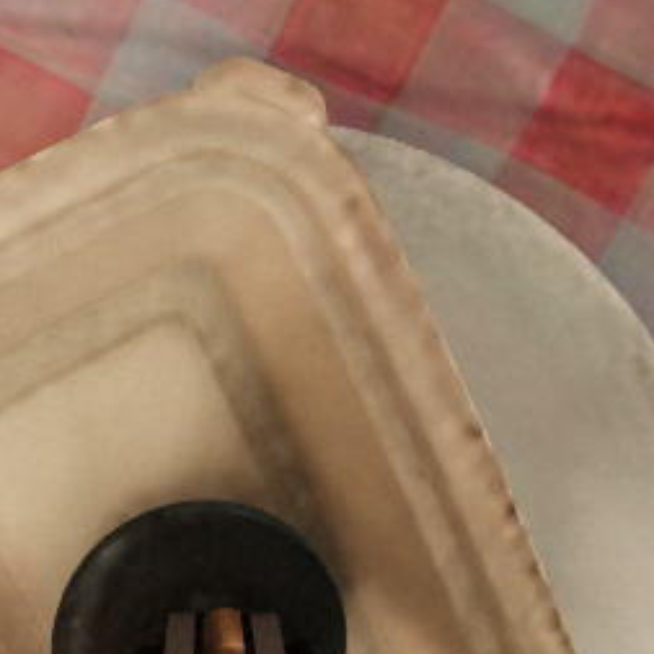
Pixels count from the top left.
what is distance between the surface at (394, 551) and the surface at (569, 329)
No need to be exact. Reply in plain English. Straight line: 6 centimeters.
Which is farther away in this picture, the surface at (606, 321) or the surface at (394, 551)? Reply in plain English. The surface at (606, 321) is deeper.
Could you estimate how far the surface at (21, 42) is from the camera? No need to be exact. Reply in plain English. The surface at (21, 42) sits about 11 centimeters away.
